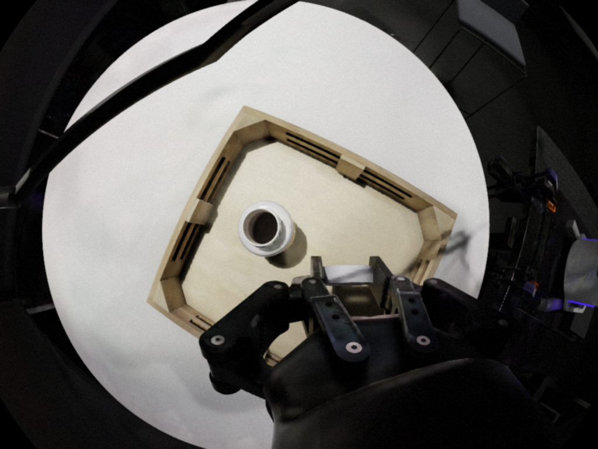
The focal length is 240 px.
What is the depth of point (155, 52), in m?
0.336
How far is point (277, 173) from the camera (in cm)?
30.6
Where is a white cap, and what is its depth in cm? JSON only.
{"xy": [358, 271], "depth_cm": 14.5}
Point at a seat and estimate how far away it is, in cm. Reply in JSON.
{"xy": [473, 18], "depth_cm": 56.9}
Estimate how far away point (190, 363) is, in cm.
29.3
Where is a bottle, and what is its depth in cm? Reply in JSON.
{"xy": [263, 225], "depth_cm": 29.9}
